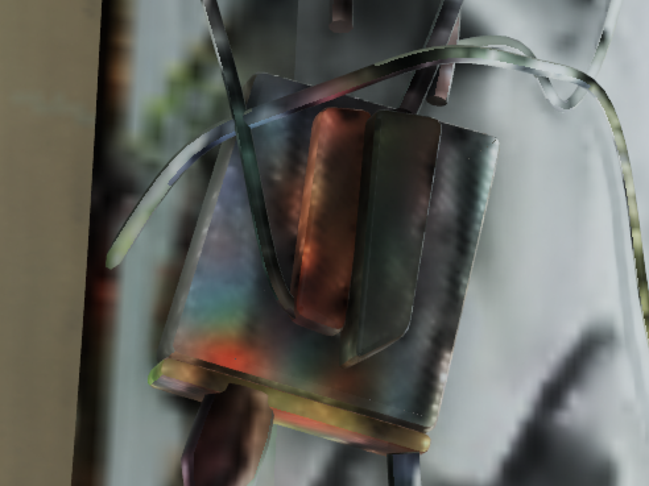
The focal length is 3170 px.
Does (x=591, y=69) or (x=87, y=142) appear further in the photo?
(x=591, y=69)

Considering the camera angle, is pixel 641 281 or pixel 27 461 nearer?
pixel 27 461

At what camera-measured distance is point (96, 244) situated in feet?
2.453

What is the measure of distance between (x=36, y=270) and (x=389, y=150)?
8.6 centimetres

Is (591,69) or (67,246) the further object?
(591,69)

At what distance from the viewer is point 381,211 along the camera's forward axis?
72.9 centimetres

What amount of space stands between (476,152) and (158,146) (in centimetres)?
7.6

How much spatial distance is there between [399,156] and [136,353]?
0.078m

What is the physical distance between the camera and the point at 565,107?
2.538 ft

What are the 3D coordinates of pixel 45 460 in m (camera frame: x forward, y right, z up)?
(0.712, -0.063, -0.049)

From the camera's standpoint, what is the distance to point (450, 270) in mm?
747

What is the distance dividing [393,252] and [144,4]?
91mm

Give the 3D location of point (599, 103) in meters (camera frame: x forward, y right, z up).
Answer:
(0.768, 0.067, 0.034)

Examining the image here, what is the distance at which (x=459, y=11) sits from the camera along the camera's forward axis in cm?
75.5

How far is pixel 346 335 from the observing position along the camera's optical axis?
73.1 cm

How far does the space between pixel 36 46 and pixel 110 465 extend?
99mm

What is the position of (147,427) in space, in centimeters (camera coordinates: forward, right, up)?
(74.2, -4.2, -4.3)

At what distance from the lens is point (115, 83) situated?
0.756 m

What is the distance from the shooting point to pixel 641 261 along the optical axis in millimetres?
760

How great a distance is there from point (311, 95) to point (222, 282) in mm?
48

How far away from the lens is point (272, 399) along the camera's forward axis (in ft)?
2.406
